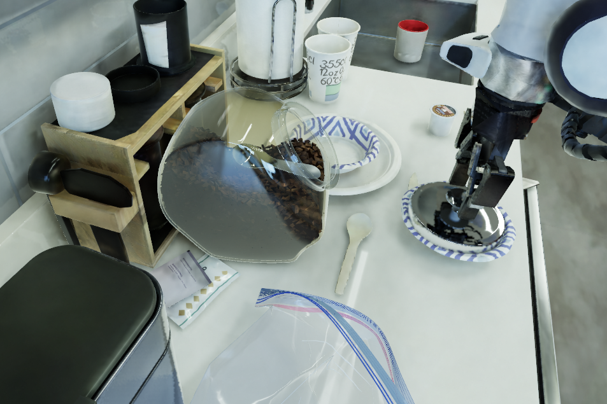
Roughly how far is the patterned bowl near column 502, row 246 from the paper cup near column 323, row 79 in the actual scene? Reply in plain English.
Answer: roughly 45.3 cm
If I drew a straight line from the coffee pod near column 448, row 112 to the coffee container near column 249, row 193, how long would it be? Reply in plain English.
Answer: It comes to 47.4 cm.
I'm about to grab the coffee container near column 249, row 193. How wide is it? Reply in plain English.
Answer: I'd put it at 20.9 cm.
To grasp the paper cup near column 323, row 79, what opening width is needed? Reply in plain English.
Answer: About 7.0 cm.
